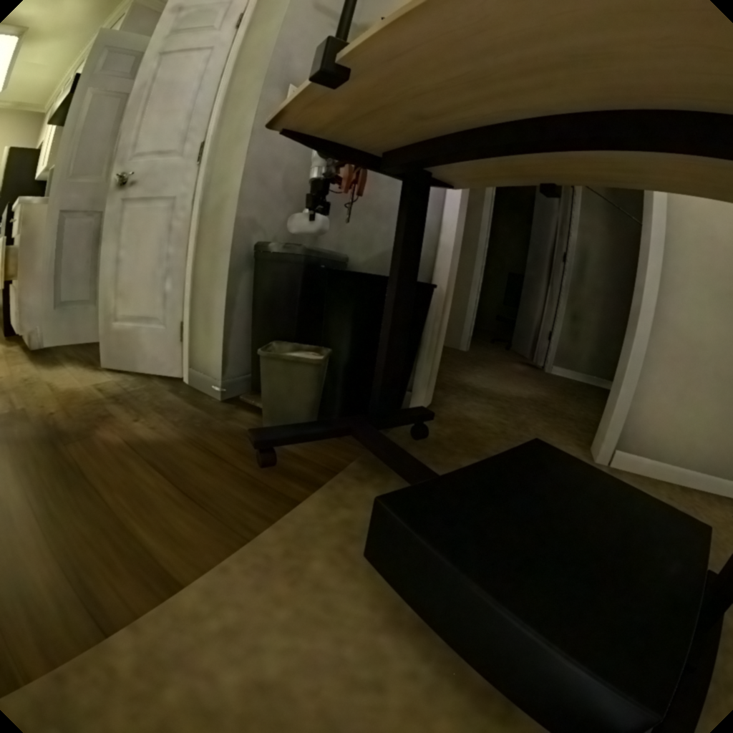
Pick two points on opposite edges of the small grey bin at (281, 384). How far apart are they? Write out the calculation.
Real size ≈ 21.1 cm
Edge pixels: (261, 384), (324, 379)
Apparent size = √((324 - 261)² + (384 - 379)²) = 63 px
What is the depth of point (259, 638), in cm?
41.1
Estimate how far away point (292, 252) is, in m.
1.118
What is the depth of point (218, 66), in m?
1.026
